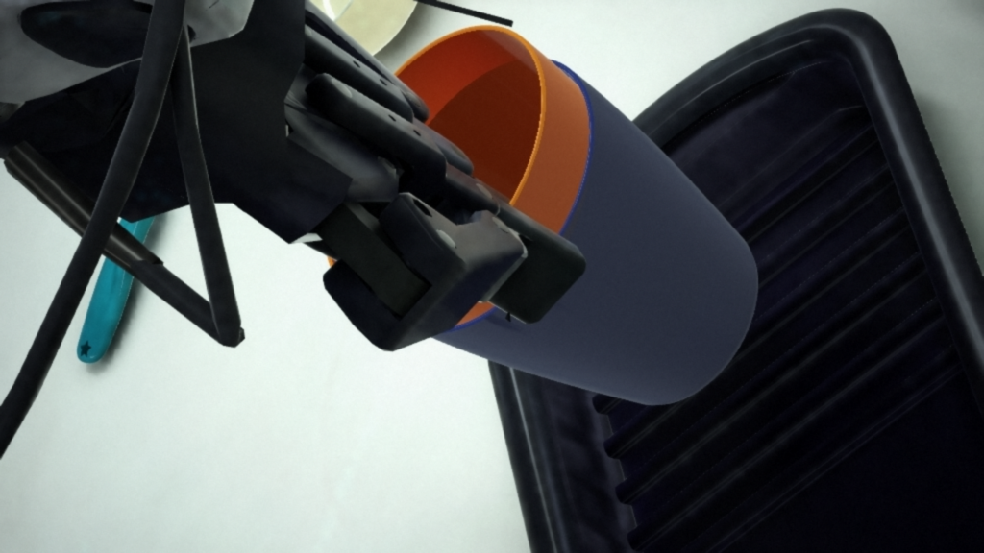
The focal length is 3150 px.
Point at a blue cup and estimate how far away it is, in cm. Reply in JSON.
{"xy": [650, 284], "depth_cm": 79.2}
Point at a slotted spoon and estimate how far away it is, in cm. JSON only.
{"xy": [110, 275], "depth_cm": 112.0}
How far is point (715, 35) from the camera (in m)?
0.945
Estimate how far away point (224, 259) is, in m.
0.590
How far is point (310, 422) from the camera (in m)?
1.011
